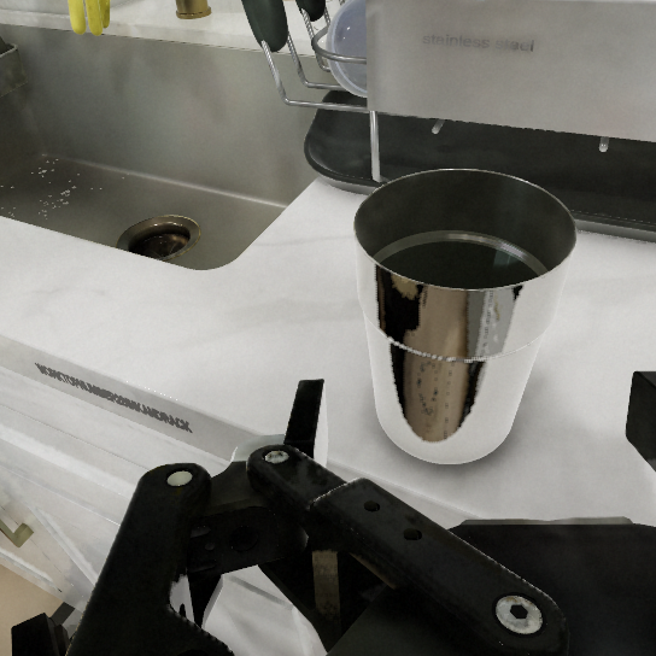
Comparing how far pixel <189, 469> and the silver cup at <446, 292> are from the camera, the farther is the silver cup at <446, 292>.
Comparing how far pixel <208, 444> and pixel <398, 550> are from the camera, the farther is pixel <208, 444>.
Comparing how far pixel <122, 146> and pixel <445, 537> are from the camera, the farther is pixel <122, 146>.
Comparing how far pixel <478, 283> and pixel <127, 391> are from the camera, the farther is pixel <127, 391>.
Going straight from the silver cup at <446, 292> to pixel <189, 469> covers 8.2 centimetres.
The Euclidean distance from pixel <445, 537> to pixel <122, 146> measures 92.9 centimetres.
